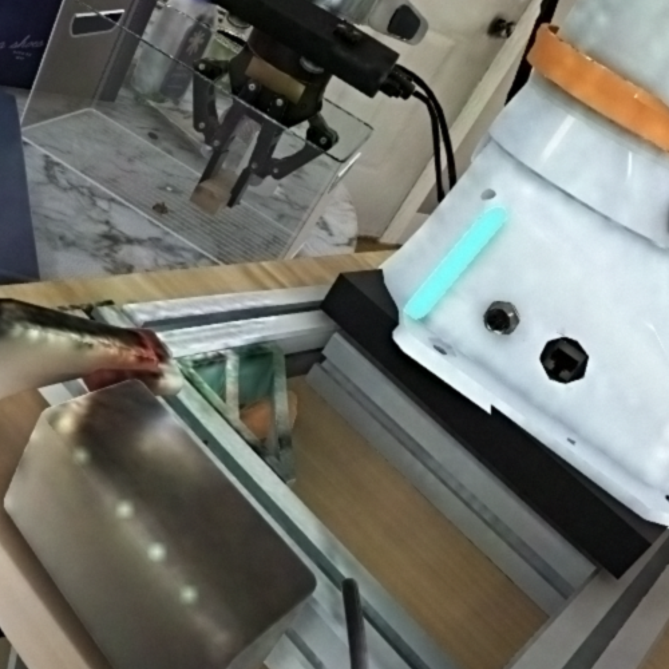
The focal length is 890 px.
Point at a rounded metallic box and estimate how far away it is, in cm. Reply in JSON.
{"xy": [196, 621], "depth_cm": 26.6}
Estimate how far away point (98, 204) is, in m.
0.701
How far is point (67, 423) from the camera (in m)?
0.308
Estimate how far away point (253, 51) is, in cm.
69.6
